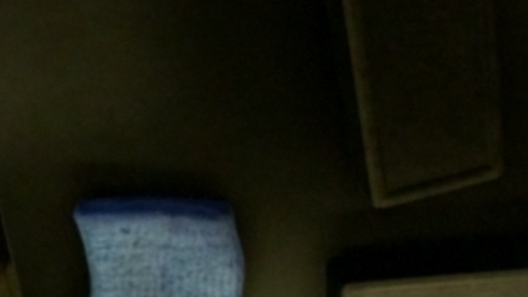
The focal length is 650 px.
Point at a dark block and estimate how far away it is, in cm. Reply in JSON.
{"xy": [434, 113], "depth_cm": 23.2}
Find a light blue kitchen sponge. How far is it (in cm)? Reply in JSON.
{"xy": [193, 283], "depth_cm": 26.8}
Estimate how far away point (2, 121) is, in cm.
25.8
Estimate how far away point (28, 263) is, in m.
0.286
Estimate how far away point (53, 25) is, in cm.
24.2
